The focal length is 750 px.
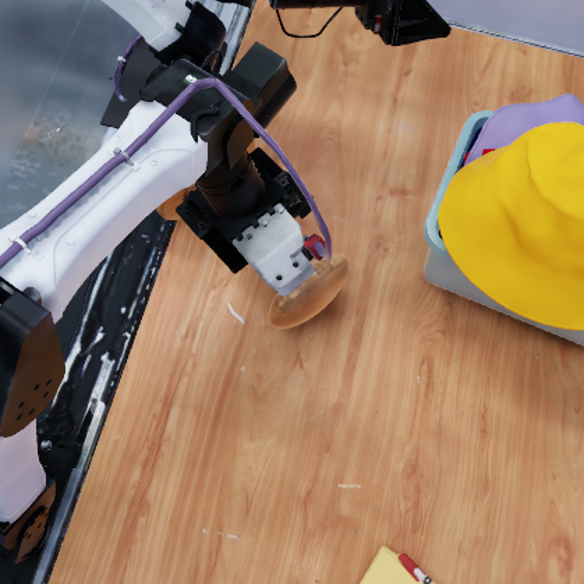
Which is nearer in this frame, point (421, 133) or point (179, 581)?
point (179, 581)

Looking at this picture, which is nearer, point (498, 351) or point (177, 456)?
point (177, 456)

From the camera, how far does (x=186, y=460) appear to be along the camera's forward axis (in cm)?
89.2

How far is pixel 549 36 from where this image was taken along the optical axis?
1237 millimetres

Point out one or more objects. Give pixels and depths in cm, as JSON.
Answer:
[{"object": "yellow hat", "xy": [566, 232], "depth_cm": 74.9}]

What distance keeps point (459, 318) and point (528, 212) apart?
244mm

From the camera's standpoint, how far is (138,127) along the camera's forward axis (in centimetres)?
55.5

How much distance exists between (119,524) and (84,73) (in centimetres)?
62.2

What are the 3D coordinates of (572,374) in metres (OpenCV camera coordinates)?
(0.356, 0.104, 0.961)

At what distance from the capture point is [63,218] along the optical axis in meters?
0.510

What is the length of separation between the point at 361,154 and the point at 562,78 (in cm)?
35.5

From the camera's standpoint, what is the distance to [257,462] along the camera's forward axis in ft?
2.941

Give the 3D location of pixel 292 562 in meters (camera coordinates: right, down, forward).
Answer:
(0.001, 0.297, 0.859)

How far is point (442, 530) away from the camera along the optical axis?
34.72 inches

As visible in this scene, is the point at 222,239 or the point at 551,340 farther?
the point at 551,340

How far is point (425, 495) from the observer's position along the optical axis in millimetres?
895

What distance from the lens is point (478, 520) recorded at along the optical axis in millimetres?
888

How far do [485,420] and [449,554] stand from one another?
6.36 inches
